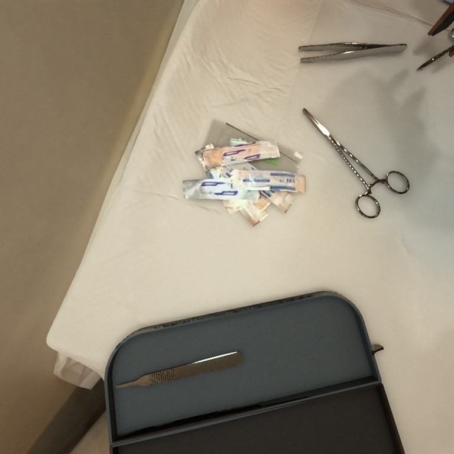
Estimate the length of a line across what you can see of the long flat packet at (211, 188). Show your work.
Real span ≈ 9.3 cm
Edge pixels: (182, 187), (260, 191)
Span in the image = √((260 - 182)² + (191 - 187)²) = 78 px
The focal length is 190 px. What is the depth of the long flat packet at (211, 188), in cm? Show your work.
Distance from the camera = focal length × real span / span in the image = 190 × 9.3 / 78 = 22.7 cm
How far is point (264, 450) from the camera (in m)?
0.181
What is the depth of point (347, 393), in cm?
19.1
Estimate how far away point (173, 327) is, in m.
0.201
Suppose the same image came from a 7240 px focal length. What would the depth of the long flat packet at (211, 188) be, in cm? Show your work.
Distance from the camera = focal length × real span / span in the image = 7240 × 9.3 / 78 = 863.2 cm
